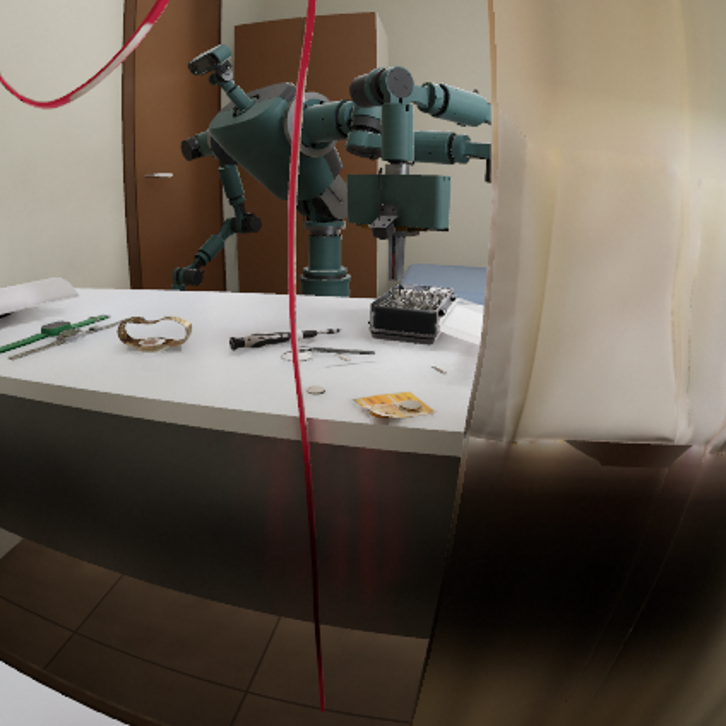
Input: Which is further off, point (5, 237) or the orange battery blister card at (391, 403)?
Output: point (5, 237)
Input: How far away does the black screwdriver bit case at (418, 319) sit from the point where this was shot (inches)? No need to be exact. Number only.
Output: 26
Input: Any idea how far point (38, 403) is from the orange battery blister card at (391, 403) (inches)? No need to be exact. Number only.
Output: 18
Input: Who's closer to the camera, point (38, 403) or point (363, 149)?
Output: point (38, 403)
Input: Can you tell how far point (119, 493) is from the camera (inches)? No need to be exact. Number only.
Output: 23
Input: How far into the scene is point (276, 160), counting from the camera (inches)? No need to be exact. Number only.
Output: 48
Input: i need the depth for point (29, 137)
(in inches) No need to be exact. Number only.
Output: 46
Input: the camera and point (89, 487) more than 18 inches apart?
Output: Yes.
